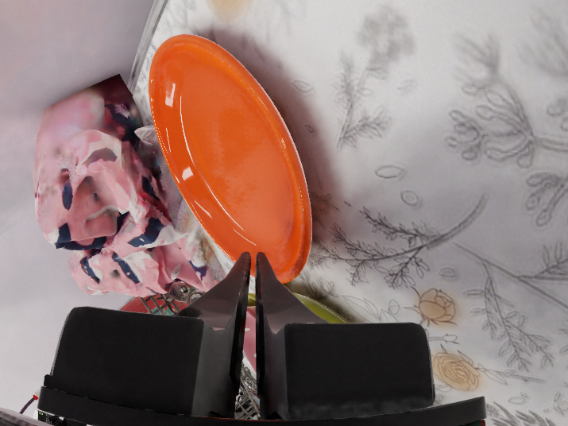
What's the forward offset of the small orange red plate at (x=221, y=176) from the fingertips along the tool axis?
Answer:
Counting only the direction the gripper points, the small orange red plate at (x=221, y=176) is ahead of the jaw tips by 65 mm.
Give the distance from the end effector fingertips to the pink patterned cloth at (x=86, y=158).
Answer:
Measured from the fingertips, the pink patterned cloth is 180 mm away.
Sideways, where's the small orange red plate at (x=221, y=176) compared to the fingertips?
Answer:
Compared with the fingertips, the small orange red plate at (x=221, y=176) sits off to the side by 24 mm left.
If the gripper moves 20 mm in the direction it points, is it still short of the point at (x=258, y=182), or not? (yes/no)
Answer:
yes
